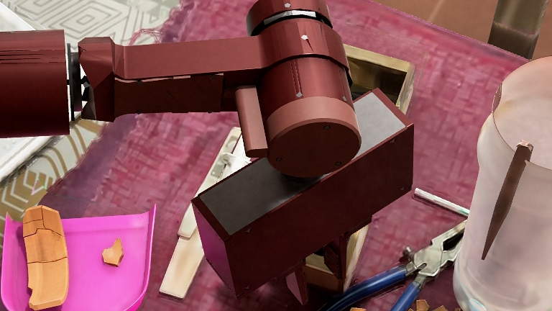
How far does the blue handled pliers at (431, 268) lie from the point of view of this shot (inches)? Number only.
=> 39.8
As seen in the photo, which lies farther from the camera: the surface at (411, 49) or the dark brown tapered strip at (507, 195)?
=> surface at (411, 49)
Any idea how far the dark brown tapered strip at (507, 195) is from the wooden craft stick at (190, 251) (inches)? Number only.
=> 12.8
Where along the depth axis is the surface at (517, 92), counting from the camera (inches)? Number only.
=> 33.6
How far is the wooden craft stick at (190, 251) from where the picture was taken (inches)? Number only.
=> 40.8
